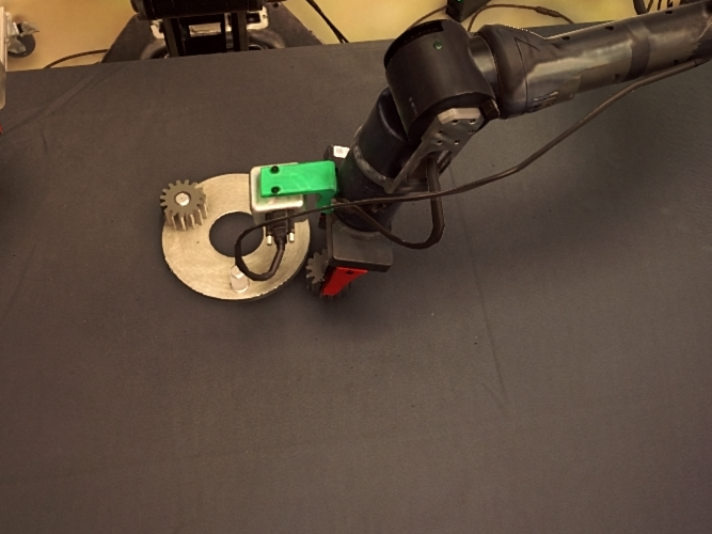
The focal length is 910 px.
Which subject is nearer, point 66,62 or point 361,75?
point 361,75

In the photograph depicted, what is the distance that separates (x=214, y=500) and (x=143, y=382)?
12.2cm

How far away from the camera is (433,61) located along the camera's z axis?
0.583 meters

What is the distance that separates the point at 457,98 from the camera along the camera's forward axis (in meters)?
0.577

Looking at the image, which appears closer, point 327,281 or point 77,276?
point 327,281

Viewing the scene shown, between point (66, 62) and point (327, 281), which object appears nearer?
point (327, 281)

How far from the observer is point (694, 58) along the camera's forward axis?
621 mm

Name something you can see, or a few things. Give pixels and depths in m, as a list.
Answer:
- planetary gear (195,215): 0.847 m

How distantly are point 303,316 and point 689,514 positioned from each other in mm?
368

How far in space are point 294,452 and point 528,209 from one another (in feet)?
1.084

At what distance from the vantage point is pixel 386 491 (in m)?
0.750

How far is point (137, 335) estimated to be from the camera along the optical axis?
81.2 cm

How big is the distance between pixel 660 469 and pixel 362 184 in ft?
1.165

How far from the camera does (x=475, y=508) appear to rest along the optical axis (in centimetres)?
74.6

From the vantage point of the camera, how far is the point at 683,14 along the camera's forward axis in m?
0.604

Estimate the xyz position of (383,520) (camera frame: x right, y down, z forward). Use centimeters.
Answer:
(2.3, 20.6, 73.9)

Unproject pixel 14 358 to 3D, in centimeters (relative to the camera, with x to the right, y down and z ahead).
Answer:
(-29.7, 7.9, 79.8)

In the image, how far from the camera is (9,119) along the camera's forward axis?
92.4cm
